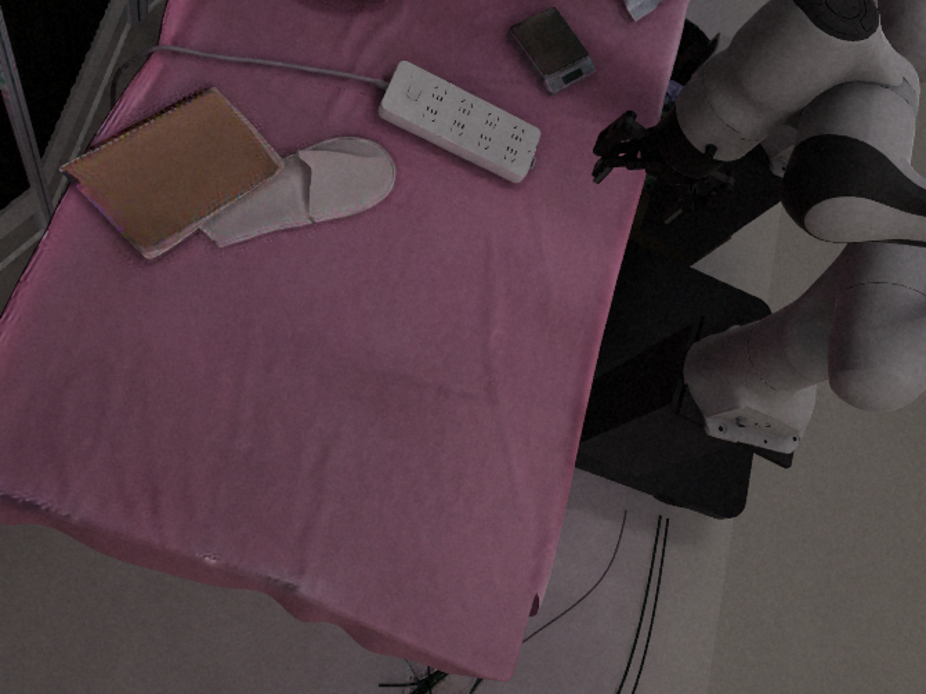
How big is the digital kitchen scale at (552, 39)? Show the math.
Physical size ~ 12.6 cm
Edges: (528, 18), (575, 84)
Apparent size = sqrt((575 - 528)**2 + (84 - 18)**2) = 81 px
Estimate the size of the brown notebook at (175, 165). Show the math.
Physical size ~ 22.1 cm
Edges: (104, 215), (244, 117)
Apparent size = sqrt((244 - 104)**2 + (215 - 117)**2) = 171 px
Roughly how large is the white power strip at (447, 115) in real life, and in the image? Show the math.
Physical size ~ 25.6 cm
Edges: (374, 79), (535, 160)
Apparent size = sqrt((535 - 374)**2 + (160 - 79)**2) = 180 px
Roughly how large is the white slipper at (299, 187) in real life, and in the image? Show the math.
Physical size ~ 22.8 cm
Edges: (229, 205), (393, 164)
Apparent size = sqrt((393 - 229)**2 + (205 - 164)**2) = 169 px
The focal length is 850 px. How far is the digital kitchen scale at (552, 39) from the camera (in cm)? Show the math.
Depth = focal length * physical size / apparent size = 850 * 12.6 / 81 = 132.2 cm
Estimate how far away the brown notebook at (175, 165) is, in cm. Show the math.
Depth = focal length * physical size / apparent size = 850 * 22.1 / 171 = 109.9 cm
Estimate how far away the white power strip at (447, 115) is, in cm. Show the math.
Depth = focal length * physical size / apparent size = 850 * 25.6 / 180 = 120.9 cm
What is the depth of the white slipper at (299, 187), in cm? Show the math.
Depth = focal length * physical size / apparent size = 850 * 22.8 / 169 = 114.7 cm
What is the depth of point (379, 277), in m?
1.141
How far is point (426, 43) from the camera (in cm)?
128.0
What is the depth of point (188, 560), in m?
0.978
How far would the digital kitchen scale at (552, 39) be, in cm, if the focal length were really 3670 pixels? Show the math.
Depth = focal length * physical size / apparent size = 3670 * 12.6 / 81 = 570.9 cm
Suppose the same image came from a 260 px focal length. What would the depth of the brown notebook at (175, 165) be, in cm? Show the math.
Depth = focal length * physical size / apparent size = 260 * 22.1 / 171 = 33.6 cm
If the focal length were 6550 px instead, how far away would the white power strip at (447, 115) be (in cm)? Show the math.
Depth = focal length * physical size / apparent size = 6550 * 25.6 / 180 = 931.6 cm
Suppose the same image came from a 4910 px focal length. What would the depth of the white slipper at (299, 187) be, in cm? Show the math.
Depth = focal length * physical size / apparent size = 4910 * 22.8 / 169 = 662.4 cm
